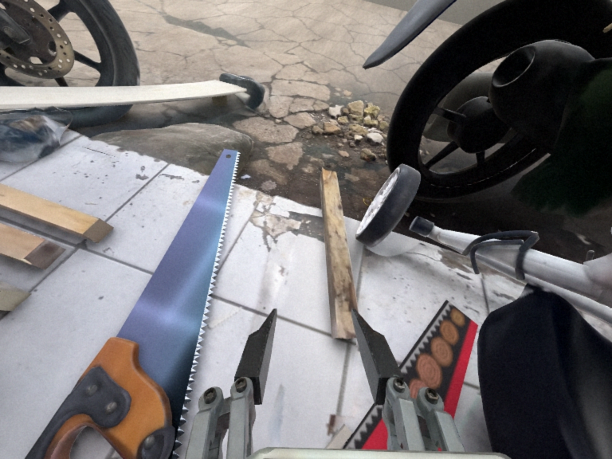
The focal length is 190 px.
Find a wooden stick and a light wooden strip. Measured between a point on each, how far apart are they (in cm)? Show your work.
Wooden stick: at (9, 244), depth ≈ 24.2 cm
Light wooden strip: at (36, 208), depth ≈ 27.2 cm
Gap across the image ≈ 4.9 cm
Depth gap = 27.2 - 24.2 = 3.0 cm
Distance = √(gap across the image² + depth gap²) = √(4.9² + 3.0²) = 5.7 cm
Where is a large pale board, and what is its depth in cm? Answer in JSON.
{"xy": [83, 99], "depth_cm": 47.0}
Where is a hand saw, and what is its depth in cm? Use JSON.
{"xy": [139, 411], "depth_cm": 18.5}
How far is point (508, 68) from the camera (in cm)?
30.7
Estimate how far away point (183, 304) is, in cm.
24.7
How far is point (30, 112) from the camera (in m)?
0.385
